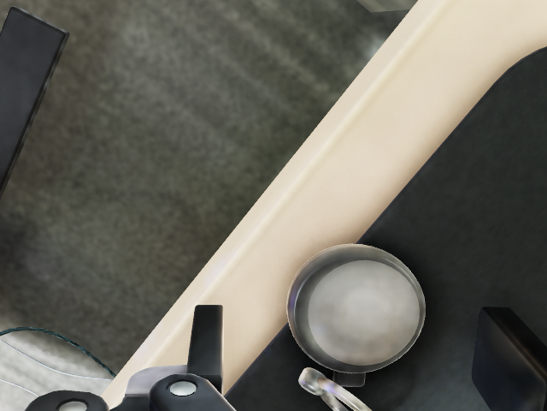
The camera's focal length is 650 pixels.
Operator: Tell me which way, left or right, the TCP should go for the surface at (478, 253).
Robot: right
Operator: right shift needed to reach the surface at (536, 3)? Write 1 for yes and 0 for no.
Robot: 1
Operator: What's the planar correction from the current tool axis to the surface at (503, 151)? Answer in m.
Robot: 0.043 m to the right, then 0.044 m up
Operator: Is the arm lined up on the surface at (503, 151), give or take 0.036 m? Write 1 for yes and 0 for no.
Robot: 0
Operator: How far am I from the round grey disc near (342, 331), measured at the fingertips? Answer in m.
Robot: 0.007 m
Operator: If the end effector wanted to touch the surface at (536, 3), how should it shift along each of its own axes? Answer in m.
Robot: 0.048 m to the right, then 0.082 m up, then 0.020 m forward
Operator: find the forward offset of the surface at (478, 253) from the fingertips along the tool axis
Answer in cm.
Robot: 1.6 cm
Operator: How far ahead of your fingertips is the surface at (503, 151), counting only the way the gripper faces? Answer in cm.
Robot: 1.6 cm
